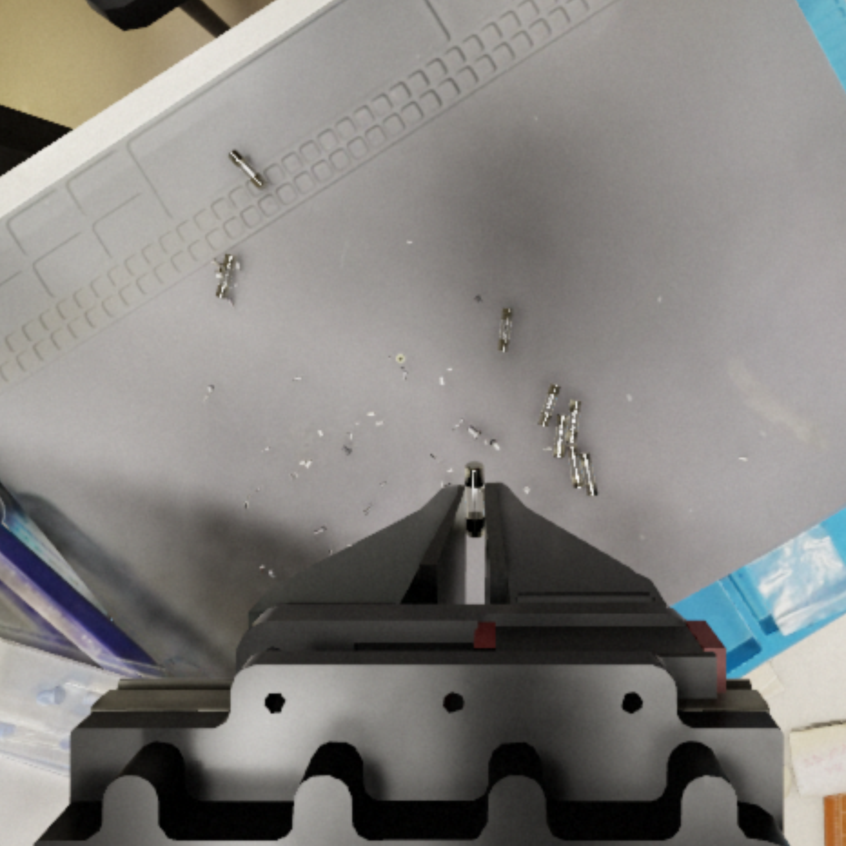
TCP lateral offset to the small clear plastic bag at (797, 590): 14 cm to the right.
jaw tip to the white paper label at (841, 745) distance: 27 cm.
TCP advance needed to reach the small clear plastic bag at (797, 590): 12 cm.
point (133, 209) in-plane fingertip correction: 15 cm to the left and 11 cm up.
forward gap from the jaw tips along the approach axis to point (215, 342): 11 cm.
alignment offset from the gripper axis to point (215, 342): 12 cm to the left and 5 cm up.
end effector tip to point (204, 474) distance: 17 cm.
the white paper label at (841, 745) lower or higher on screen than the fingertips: Lower.
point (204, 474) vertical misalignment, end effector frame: 1 cm down.
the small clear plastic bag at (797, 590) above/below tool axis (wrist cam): 6 cm down.
